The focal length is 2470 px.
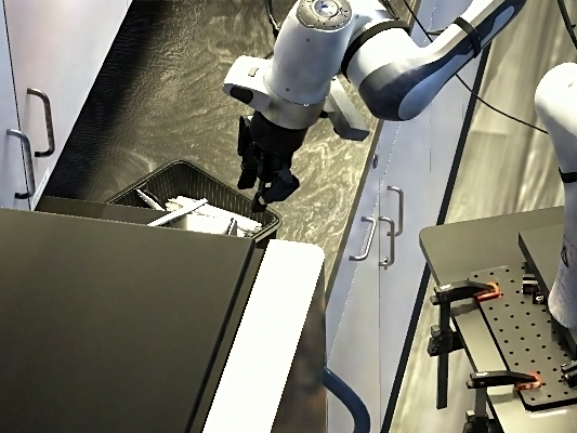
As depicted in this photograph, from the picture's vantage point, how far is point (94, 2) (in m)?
3.336

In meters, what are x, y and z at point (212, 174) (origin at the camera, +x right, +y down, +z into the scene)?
(-0.118, -0.065, 3.828)

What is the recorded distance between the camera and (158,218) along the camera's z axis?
3.323 metres

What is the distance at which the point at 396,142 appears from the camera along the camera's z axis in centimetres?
435.4

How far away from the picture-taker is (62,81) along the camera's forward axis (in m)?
3.225

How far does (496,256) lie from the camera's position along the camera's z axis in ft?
12.688

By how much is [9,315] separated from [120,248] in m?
0.138

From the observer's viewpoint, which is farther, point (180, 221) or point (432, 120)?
point (432, 120)

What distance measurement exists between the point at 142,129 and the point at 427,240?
51.4cm

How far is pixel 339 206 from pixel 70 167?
44.4 cm

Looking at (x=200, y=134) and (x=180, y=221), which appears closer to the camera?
(x=180, y=221)

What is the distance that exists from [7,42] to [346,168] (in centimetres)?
107.7

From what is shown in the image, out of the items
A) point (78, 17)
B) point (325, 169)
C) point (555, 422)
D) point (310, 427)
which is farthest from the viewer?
point (325, 169)

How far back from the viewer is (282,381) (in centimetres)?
225.1

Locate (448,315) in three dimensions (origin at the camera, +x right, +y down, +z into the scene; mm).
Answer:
(245, 152, 3778)

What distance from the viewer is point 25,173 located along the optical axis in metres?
3.112

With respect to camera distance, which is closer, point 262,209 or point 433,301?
point 262,209

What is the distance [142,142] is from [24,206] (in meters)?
0.909

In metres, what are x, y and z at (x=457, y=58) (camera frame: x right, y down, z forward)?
(0.216, -0.201, 3.155)

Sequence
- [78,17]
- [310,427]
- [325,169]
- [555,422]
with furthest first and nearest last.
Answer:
[325,169], [555,422], [78,17], [310,427]

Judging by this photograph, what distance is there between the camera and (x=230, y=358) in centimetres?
227.6

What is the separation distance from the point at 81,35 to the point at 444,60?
0.499m

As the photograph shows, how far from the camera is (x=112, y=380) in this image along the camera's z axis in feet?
7.404
